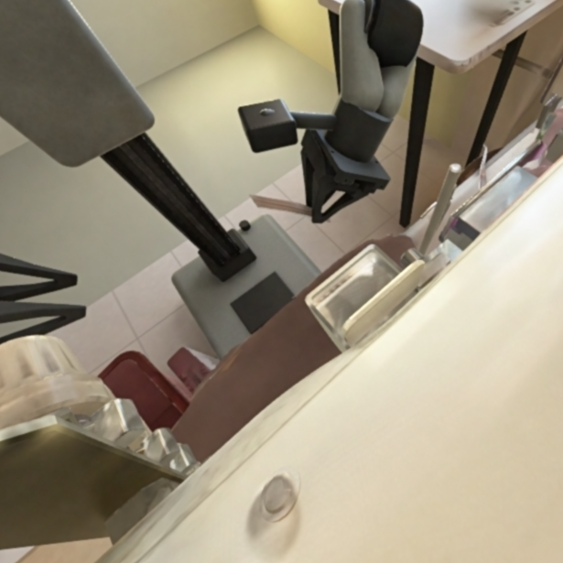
- camera depth of pixel (x=395, y=535) (centimetres): 4.2
- camera depth of pixel (x=189, y=138) (centimetres): 196.3
- distance camera to pixel (x=201, y=286) (centimetres): 125.3
- distance from camera to pixel (x=19, y=372) (centimetres): 9.9
- pixel (x=150, y=144) camera range (centimetres): 75.2
- range pixel (x=201, y=286) to pixel (x=229, y=275) (centimetres): 11.7
